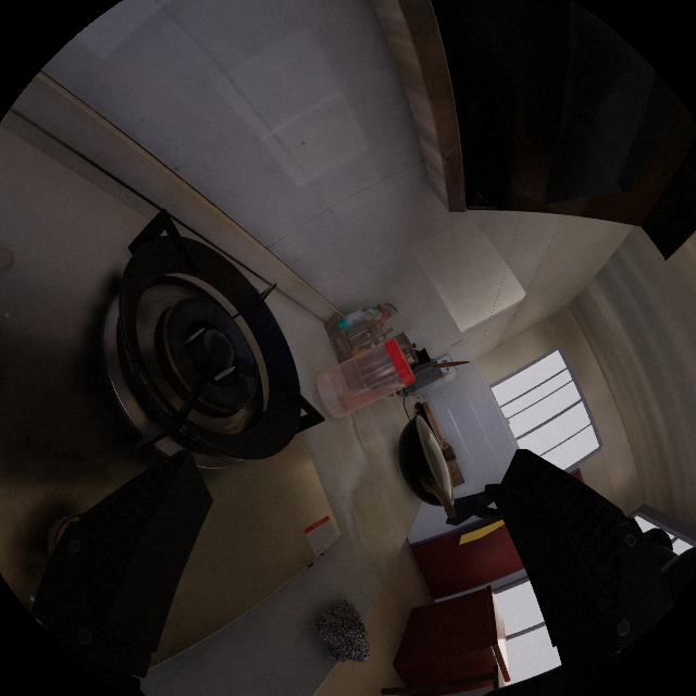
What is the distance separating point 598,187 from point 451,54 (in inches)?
11.31

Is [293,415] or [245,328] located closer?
[293,415]

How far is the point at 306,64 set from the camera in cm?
22.7

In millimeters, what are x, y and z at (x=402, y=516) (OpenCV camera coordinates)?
(141, 433, 639)

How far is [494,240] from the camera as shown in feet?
2.577

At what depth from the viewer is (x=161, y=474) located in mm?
69

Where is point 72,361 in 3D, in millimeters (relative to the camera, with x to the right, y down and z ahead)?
(-197, 10, 137)

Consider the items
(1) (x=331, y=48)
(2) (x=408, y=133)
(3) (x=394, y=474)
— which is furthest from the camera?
(3) (x=394, y=474)

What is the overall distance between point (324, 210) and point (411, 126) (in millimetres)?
219

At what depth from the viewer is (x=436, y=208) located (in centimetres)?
57.3

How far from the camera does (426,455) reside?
728 mm

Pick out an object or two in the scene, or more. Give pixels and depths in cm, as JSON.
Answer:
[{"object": "black wok", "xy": [412, 445], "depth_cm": 77.2}, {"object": "tray", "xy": [332, 322], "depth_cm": 80.0}, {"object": "burner ring", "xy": [194, 314], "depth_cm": 26.1}, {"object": "black pot support", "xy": [271, 424], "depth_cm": 28.7}, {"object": "grey steel wool scrubber", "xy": [345, 645], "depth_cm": 18.0}, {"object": "red lidded plastic jar", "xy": [365, 373], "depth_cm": 52.1}]

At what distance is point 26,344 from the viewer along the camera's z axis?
0.334 ft

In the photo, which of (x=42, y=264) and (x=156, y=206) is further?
(x=156, y=206)

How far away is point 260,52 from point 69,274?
0.314 metres

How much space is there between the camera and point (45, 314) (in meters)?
0.122

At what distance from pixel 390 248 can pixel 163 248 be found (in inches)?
21.18

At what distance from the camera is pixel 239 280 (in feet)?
1.131
